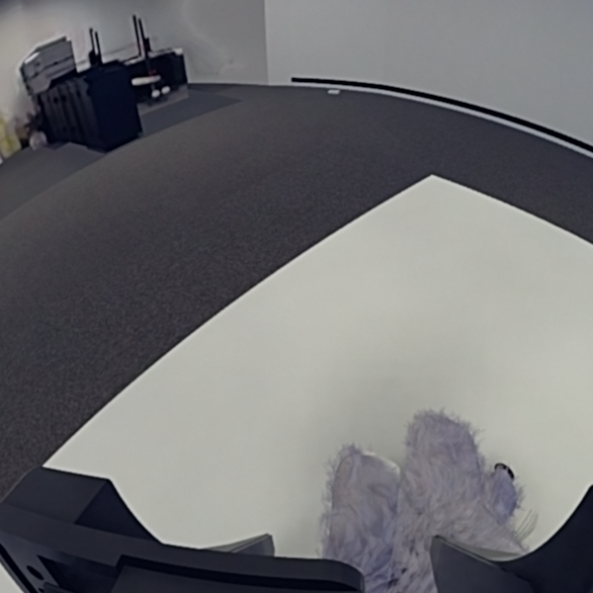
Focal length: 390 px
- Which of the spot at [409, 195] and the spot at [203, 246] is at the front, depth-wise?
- The spot at [409, 195].
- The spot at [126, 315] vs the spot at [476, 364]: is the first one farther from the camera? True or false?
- True.
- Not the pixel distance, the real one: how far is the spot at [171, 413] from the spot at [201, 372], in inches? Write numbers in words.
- Two inches.
